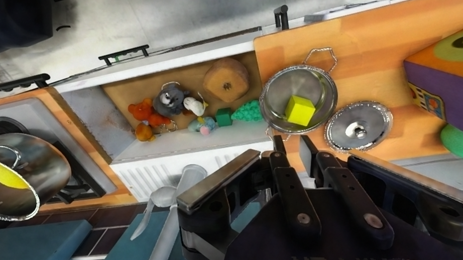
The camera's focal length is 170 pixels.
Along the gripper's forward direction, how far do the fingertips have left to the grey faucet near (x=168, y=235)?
1.1 in
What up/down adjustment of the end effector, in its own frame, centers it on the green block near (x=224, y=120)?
1.5 in down
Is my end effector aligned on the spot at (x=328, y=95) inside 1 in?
no
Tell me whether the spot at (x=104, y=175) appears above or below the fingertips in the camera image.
below
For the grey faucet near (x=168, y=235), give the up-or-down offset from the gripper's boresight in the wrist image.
5.9 in down
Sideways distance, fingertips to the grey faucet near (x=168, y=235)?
5.9 in left
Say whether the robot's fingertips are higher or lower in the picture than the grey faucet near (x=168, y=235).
higher
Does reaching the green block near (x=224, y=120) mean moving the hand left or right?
left
